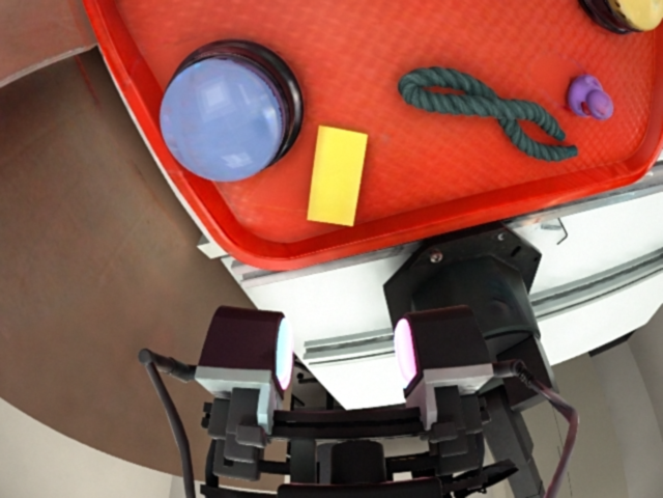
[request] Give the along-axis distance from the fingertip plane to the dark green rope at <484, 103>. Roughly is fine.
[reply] The dark green rope at <484, 103>: 9 centimeters.
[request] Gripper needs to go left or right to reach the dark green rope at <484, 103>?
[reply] For the dark green rope at <484, 103>, it's right.
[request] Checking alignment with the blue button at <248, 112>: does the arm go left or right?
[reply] Looks like left.
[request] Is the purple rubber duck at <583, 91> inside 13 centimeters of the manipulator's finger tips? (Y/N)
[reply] N
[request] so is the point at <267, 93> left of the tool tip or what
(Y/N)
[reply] Y
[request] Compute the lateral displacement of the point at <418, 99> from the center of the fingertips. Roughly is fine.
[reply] Estimate: 4 centimeters to the right.
